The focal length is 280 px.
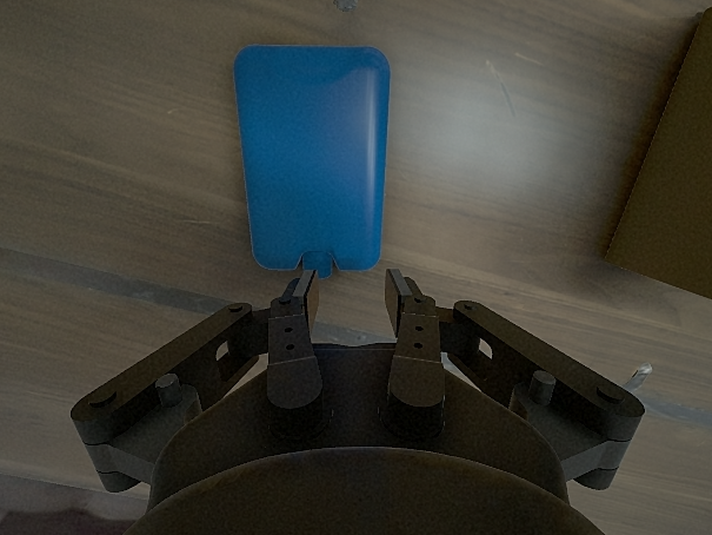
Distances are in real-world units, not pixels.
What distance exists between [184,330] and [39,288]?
4.56 inches

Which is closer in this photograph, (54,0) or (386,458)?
(386,458)

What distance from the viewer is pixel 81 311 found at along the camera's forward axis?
224 millimetres

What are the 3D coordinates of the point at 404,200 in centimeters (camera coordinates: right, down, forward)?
(3.4, -4.8, 20.0)

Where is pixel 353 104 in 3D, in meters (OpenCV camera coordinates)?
(-0.002, -0.091, 0.157)

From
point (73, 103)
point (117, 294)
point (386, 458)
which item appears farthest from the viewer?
point (117, 294)

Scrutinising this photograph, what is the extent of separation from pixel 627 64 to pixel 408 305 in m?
0.212

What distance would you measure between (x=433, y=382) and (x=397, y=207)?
0.513 ft

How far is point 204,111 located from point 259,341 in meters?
0.159

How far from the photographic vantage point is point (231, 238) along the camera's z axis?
206mm

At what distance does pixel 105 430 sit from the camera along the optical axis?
0.062 meters

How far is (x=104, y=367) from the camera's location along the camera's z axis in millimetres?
242

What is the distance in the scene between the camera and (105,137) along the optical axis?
0.182m

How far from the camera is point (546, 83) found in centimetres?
17.8

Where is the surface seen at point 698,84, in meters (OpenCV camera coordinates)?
(0.196, -0.105, 0.166)

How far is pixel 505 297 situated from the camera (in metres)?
0.227

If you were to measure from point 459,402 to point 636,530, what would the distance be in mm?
484

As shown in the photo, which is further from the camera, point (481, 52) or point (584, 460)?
point (481, 52)

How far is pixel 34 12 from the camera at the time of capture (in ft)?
0.523

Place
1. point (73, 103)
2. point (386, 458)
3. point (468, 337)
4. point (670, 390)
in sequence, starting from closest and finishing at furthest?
1. point (386, 458)
2. point (468, 337)
3. point (73, 103)
4. point (670, 390)

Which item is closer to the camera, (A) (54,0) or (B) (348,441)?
(B) (348,441)

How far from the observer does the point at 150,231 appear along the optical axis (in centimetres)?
20.3

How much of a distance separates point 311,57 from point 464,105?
0.325 feet
